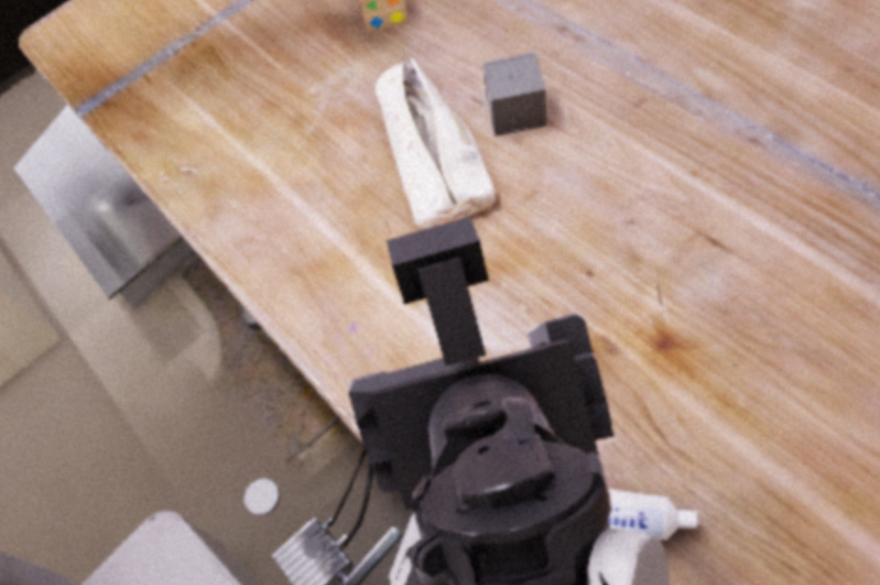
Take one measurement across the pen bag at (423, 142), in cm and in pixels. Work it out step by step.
Real size ≈ 8.3 cm
Opposite edges: (392, 153), (468, 127)
Size in the image = sqrt((468 - 392)^2 + (153 - 127)^2) = 80 px
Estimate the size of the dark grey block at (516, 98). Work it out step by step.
Real size ≈ 7.4 cm
Opposite edges: (508, 58), (523, 130)
Size in the image = sqrt((523 - 508)^2 + (130 - 58)^2) = 74 px
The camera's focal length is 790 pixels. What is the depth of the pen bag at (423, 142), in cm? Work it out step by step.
Depth = focal length * real size / size in the image = 790 * 8.3 / 80 = 82.0 cm
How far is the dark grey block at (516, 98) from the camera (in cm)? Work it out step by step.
Depth = focal length * real size / size in the image = 790 * 7.4 / 74 = 79.0 cm
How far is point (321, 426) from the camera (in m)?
1.648
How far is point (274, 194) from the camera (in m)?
0.845
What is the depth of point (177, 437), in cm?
170.6
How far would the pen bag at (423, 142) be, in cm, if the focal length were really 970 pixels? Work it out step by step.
Depth = focal length * real size / size in the image = 970 * 8.3 / 80 = 100.6 cm
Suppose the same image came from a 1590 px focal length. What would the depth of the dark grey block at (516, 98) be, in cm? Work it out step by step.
Depth = focal length * real size / size in the image = 1590 * 7.4 / 74 = 159.0 cm
